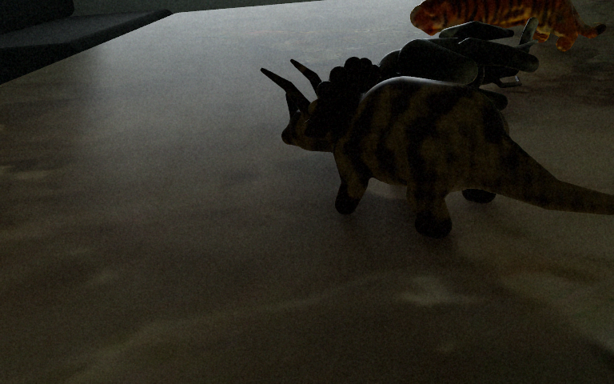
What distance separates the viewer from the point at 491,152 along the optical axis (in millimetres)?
201

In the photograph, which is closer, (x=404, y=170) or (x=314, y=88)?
(x=404, y=170)

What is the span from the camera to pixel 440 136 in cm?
19.8

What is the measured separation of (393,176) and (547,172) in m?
0.050

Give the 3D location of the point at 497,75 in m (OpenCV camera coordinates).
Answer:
(0.115, -0.070, 0.380)

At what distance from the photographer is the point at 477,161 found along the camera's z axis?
0.662ft

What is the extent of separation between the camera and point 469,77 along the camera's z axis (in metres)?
0.298

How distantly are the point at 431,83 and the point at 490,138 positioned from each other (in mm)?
28

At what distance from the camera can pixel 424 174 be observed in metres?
0.201

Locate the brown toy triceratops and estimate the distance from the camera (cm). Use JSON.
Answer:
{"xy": [421, 158], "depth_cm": 19.9}

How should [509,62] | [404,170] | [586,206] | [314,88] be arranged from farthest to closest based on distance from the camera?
[509,62]
[314,88]
[404,170]
[586,206]

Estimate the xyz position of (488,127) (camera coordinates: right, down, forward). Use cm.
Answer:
(5.8, -2.1, 20.2)

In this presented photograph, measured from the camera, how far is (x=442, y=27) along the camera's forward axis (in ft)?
1.525

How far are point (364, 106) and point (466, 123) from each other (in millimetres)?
37

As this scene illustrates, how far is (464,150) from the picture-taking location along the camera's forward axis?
198mm

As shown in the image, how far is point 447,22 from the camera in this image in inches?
18.16

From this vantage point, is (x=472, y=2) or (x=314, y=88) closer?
(x=314, y=88)
